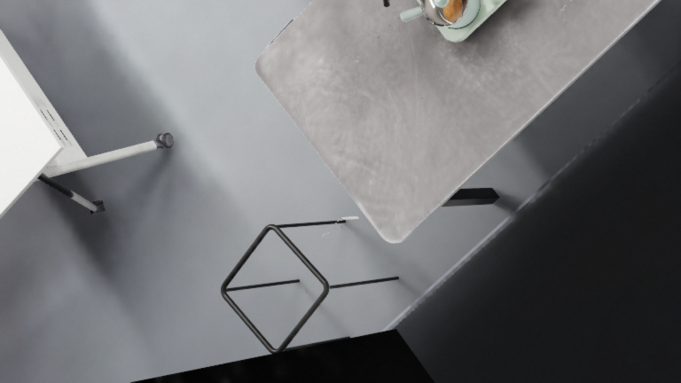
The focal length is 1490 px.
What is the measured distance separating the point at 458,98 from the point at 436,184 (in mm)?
270

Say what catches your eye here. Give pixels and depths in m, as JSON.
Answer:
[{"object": "green small steamer pot", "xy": [473, 13], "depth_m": 4.365}]

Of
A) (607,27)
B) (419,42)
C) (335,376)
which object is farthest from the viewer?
(335,376)

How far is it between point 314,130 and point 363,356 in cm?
87.4

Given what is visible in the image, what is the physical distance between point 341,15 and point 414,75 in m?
0.32

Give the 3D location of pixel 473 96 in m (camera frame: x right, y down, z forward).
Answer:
(0.400, -0.286, 4.462)

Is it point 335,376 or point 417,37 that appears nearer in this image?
point 417,37

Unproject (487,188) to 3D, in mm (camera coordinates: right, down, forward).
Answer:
(514, -11, 5212)

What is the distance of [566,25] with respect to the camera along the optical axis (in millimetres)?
4311

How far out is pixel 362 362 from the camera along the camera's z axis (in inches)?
201.07

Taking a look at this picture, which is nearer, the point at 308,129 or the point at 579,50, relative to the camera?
the point at 579,50

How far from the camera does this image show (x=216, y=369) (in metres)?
4.45

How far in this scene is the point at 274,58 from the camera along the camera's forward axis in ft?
15.80

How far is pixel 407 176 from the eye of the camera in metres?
4.58

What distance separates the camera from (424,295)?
17.412 ft

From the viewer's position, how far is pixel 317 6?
15.520 ft

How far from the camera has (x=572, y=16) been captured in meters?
4.30

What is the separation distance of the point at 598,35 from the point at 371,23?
74.8 centimetres
